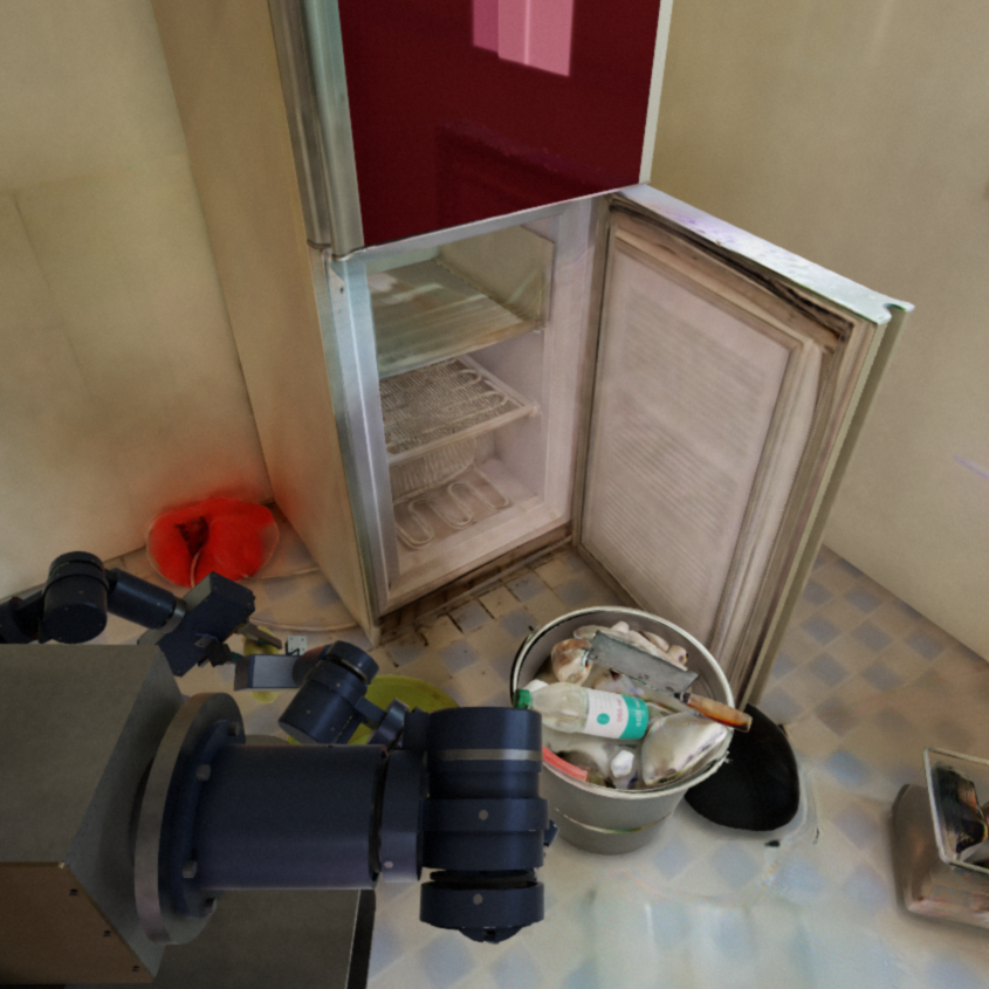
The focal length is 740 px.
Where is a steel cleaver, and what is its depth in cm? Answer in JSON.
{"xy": [647, 666], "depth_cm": 113.5}
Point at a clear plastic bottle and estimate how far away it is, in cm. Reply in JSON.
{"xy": [564, 708], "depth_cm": 104.7}
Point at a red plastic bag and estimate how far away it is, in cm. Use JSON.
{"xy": [220, 541], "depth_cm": 163.6}
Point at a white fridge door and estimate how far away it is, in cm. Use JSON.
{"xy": [716, 545], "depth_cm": 119.0}
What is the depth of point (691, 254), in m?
1.057
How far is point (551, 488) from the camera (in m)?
1.622
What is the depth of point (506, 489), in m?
1.682
